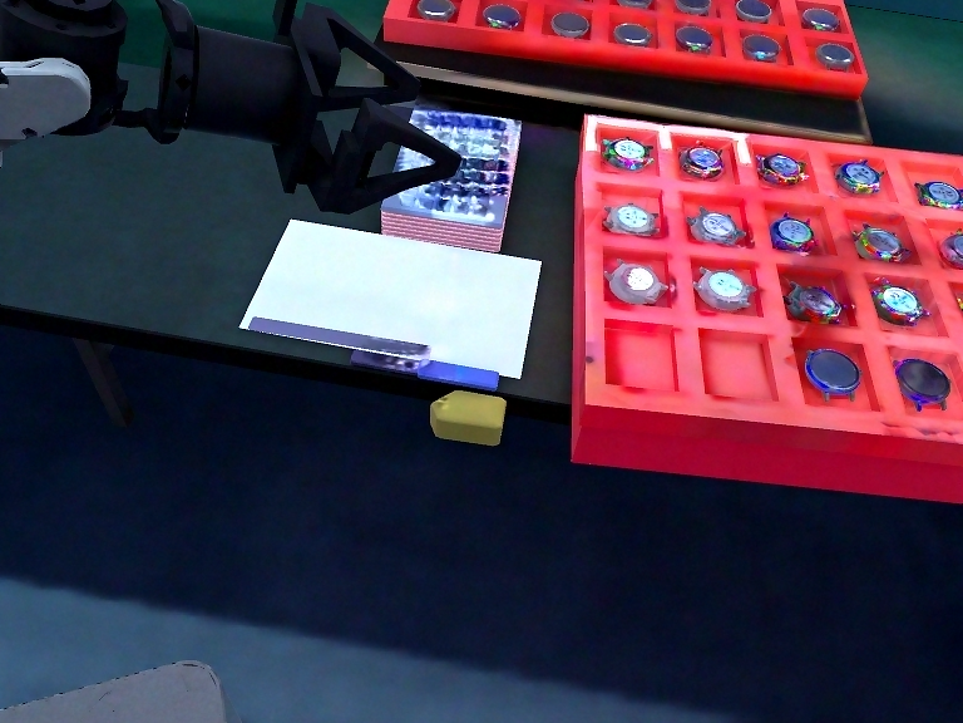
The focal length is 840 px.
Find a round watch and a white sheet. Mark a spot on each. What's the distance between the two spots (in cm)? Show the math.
Round watch: pixel (841, 368), depth: about 66.0 cm
White sheet: pixel (482, 314), depth: about 78.0 cm
Difference in the image plane: about 28.7 cm
Depth difference = 78.0 - 66.0 = 12.0 cm
Distance = sqrt(difference in the image plane^2 + depth difference^2) = sqrt(28.7^2 + 12.0^2) = 31.1 cm
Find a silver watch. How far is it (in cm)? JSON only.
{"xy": [789, 168], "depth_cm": 81.7}
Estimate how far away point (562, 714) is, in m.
1.317
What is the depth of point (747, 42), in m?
0.960
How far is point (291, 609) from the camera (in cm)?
139.2
